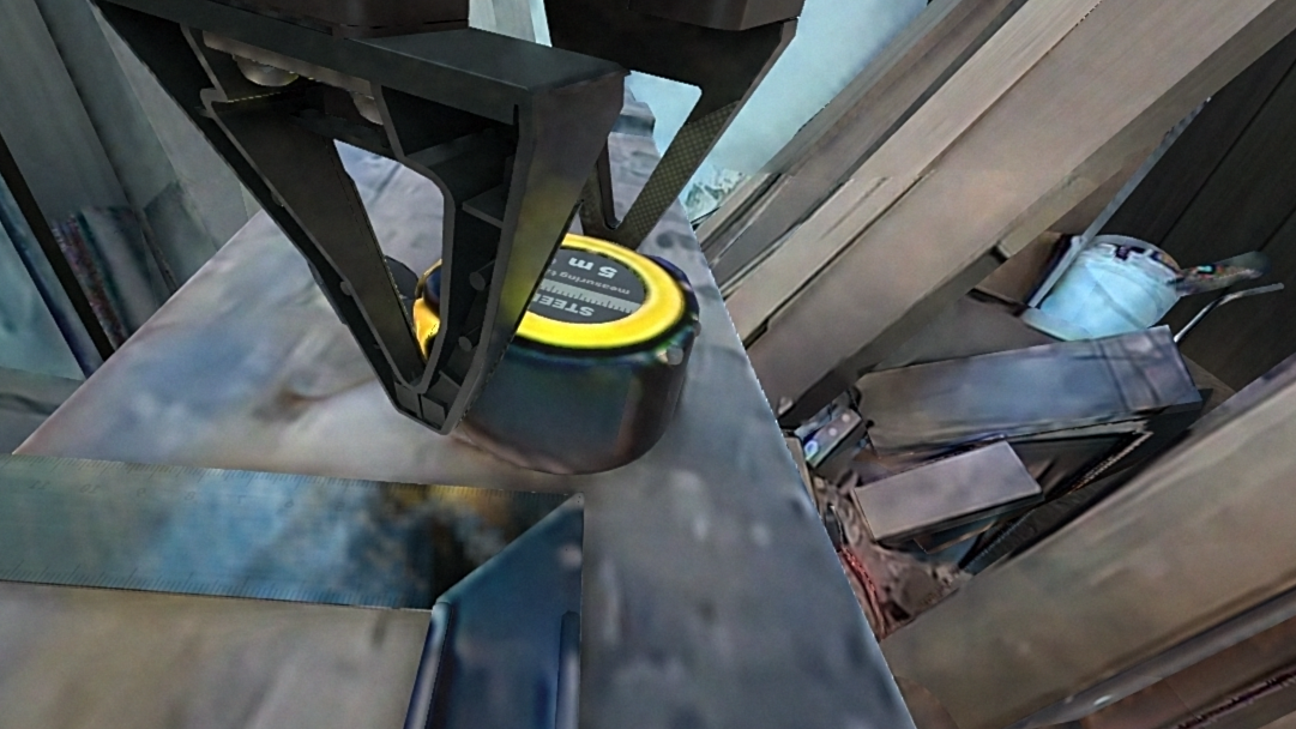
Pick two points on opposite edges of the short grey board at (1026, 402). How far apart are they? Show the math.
Actual size ~ 12.6 cm
Edge pixels: (1019, 349), (1031, 432)
Size in pixels = sqrt((1031 - 1019)**2 + (432 - 349)**2) = 84 px
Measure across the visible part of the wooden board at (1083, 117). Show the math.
Actual size ~ 17.3 cm
Edge pixels: (1035, 67), (1126, 162)
Size in pixels = sqrt((1126 - 1035)**2 + (162 - 67)**2) = 132 px
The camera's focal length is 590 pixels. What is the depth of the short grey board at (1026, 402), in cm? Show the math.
Distance = focal length * actual size / size in pixels = 590 * 12.6 / 84 = 88.5 cm
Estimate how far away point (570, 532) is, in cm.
11.6
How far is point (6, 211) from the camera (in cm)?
34.8
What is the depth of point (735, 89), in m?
0.148
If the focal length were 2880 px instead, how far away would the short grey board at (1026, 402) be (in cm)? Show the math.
Distance = focal length * actual size / size in pixels = 2880 * 12.6 / 84 = 432.0 cm
